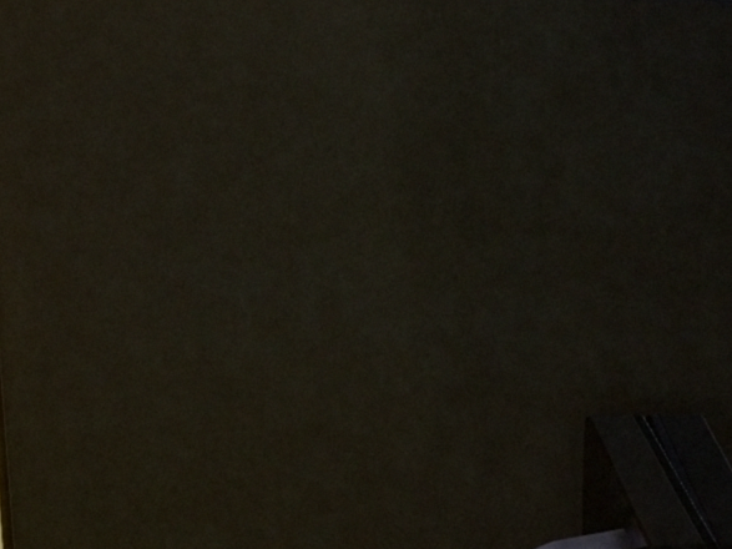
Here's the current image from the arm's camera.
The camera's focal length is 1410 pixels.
Operator: What's the distance from my viewpoint to the spot at [258, 401]? I need it in centimetres. Digits only.
Robot: 23.7
Operator: Please give distance of the spot at [521, 383] from the spot at [264, 232]. I need it in centimetres. Digits only.
Robot: 4.8
Operator: how far is the spot at [62, 442] from the spot at [258, 401] in real life
I need it in centimetres. Digits only.
Robot: 4.6
Operator: Which is at less depth: the spot at [277, 19] or the spot at [146, 467]?
Robot: spot at [277, 19]
Operator: which one is more distant the spot at [264, 232] or the spot at [62, 442]
Robot: spot at [62, 442]
Operator: How far is the spot at [19, 119] from me, looking through this camera? I need it in centimetres. Digits only.
Robot: 24.6
Operator: Less than 9 centimeters between the lens and the spot at [521, 383]?
Robot: No.
